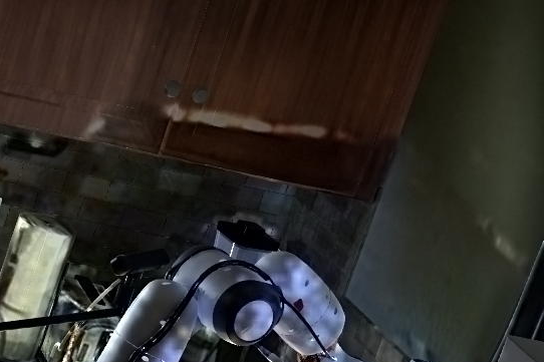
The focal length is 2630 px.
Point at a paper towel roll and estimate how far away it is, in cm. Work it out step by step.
Location: (39, 250)
Edge pixels: (2, 265), (59, 284)
Size in pixels = sqrt((59 - 2)**2 + (284 - 265)**2) = 60 px
Physical size ~ 11.8 cm
Distance = focal length * physical size / size in pixels = 2630 * 11.8 / 60 = 517.2 cm
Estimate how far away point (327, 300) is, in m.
4.166
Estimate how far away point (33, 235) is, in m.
5.171
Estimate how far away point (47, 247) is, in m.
5.175
